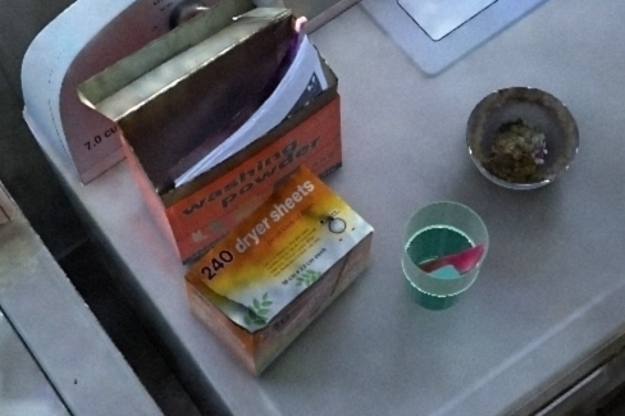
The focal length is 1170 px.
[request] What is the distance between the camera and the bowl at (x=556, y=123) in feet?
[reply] 4.4
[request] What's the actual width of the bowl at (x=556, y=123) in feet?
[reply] 0.4
